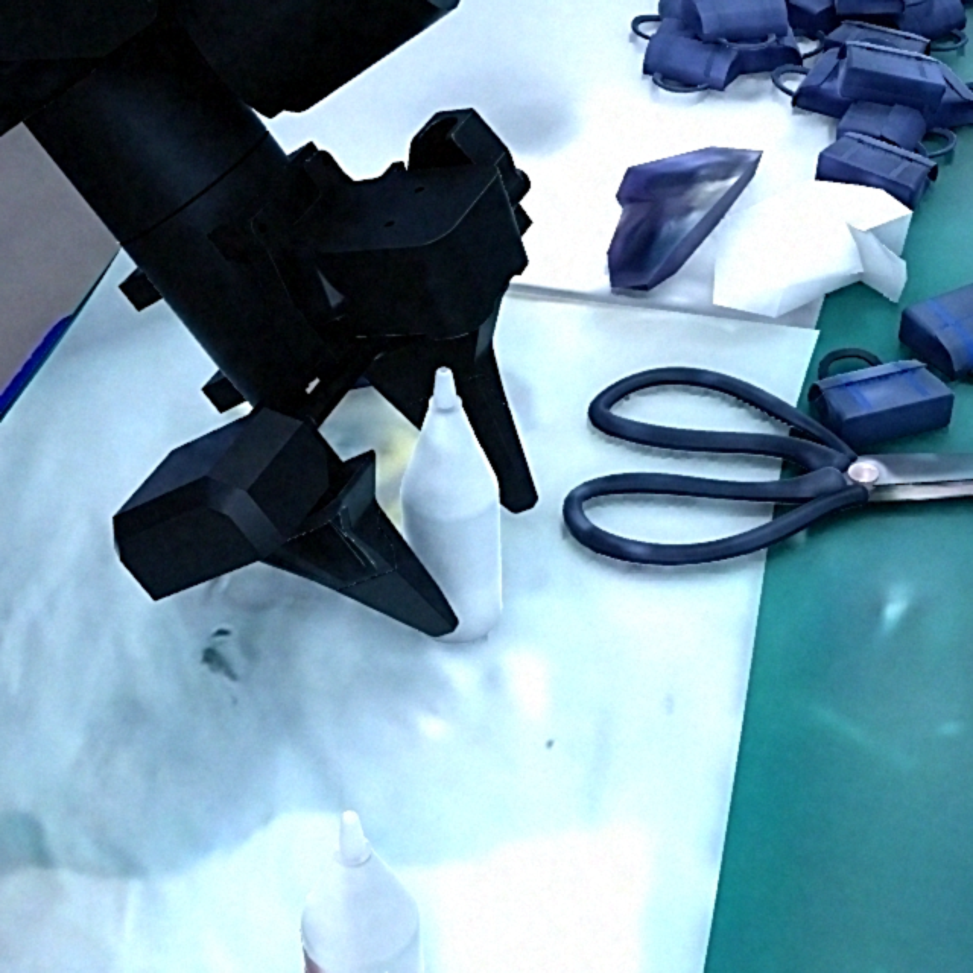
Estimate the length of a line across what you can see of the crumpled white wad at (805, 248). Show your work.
Actual size ~ 7.7 cm
Edge pixels: (716, 244), (901, 254)
Apparent size = sqrt((901 - 716)**2 + (254 - 244)**2) = 185 px
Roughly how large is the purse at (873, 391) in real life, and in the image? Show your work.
Actual size ~ 4.6 cm
Edge pixels: (814, 406), (936, 377)
Apparent size = sqrt((936 - 814)**2 + (406 - 377)**2) = 125 px
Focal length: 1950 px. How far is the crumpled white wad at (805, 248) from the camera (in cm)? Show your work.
Distance = focal length * actual size / apparent size = 1950 * 7.7 / 185 = 81.2 cm
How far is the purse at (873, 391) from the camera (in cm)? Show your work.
Distance = focal length * actual size / apparent size = 1950 * 4.6 / 125 = 71.8 cm
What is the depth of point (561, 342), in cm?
77.3
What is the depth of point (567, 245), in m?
0.824
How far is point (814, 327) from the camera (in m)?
0.777
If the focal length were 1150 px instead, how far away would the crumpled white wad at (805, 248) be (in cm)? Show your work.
Distance = focal length * actual size / apparent size = 1150 * 7.7 / 185 = 47.9 cm
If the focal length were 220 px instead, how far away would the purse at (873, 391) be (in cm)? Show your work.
Distance = focal length * actual size / apparent size = 220 * 4.6 / 125 = 8.1 cm
